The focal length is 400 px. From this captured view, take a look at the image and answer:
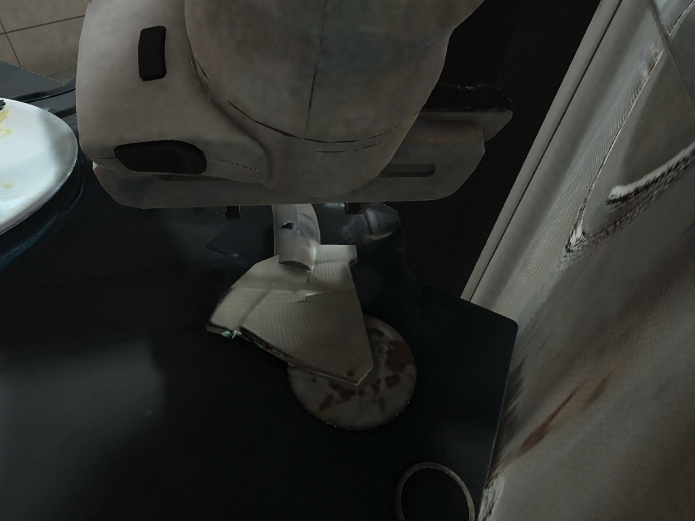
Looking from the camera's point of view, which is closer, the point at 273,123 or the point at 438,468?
the point at 273,123

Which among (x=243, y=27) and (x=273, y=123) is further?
(x=273, y=123)

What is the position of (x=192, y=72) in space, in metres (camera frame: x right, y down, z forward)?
(-0.053, -0.064, 0.137)

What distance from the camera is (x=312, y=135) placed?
0.405 feet

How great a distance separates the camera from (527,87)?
46.1cm

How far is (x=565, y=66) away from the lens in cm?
47.8

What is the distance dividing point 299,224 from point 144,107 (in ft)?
0.50

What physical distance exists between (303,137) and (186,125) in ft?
0.14

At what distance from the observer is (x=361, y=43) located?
0.291 feet

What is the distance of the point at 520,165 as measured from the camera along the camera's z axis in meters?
0.58

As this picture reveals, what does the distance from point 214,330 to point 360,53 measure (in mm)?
184

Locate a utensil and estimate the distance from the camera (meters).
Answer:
[360, 374], 0.235 meters

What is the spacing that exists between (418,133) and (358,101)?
0.08m

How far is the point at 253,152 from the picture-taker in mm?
137

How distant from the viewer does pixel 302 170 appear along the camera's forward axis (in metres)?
0.15

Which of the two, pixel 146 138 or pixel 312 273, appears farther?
pixel 312 273

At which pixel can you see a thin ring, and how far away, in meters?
[469,503], 0.196 meters

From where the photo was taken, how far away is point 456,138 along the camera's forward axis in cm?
19.4

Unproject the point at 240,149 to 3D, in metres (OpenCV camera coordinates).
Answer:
(-0.037, -0.038, 0.137)
